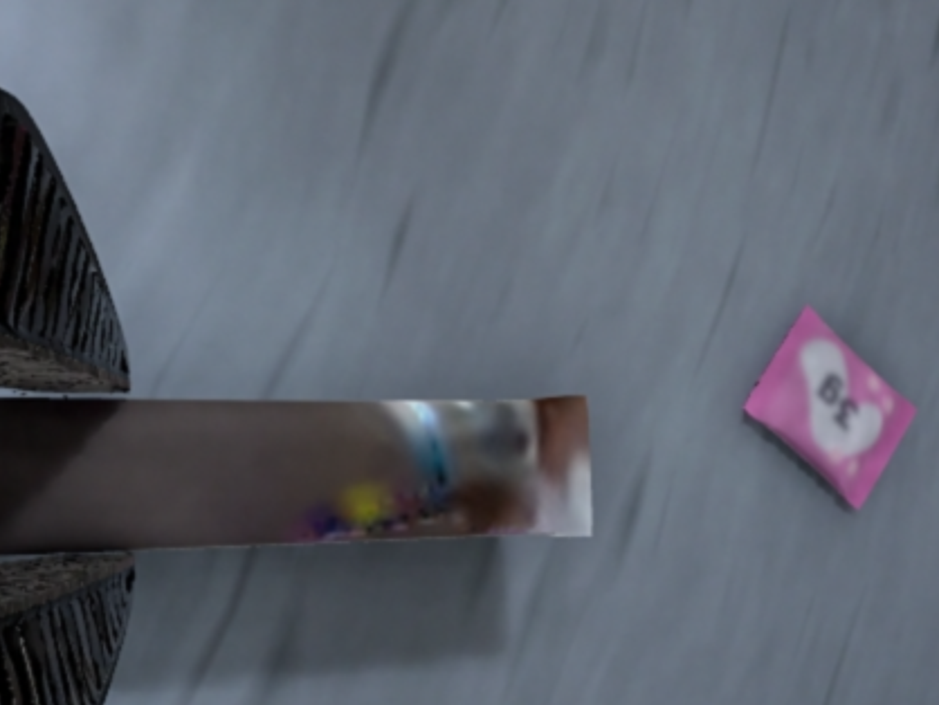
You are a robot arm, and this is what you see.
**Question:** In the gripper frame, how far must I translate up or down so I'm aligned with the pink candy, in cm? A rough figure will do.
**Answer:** up by 1

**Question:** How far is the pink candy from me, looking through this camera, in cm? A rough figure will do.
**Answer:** 29

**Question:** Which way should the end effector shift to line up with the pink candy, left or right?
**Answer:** right

